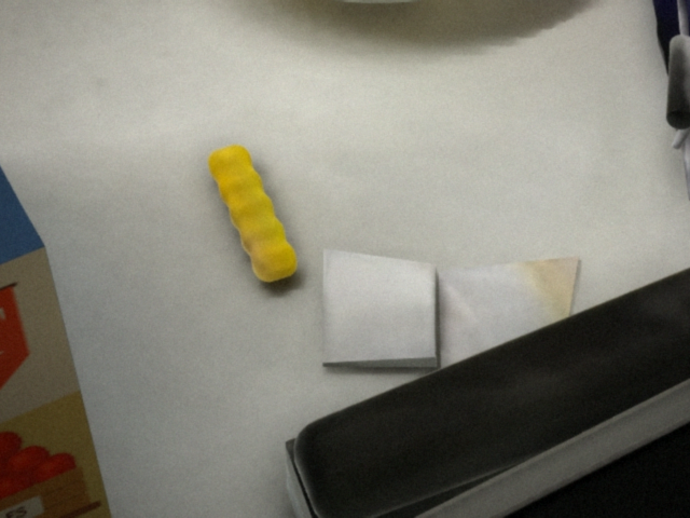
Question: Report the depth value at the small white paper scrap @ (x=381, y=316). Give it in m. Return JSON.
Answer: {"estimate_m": 0.759}

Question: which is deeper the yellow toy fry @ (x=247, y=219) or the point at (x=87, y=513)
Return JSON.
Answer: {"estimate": "yellow toy fry @ (x=247, y=219)"}

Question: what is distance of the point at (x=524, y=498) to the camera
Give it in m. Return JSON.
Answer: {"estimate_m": 0.603}

